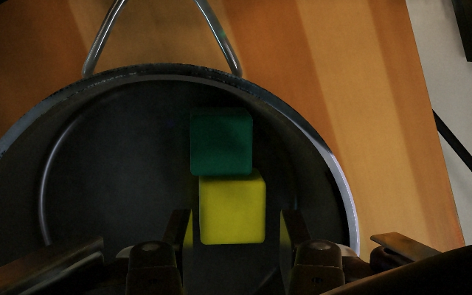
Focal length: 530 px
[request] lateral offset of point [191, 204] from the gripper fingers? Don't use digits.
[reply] left two centimetres
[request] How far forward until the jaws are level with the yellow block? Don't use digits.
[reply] two centimetres
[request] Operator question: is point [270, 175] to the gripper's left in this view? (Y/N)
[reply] N
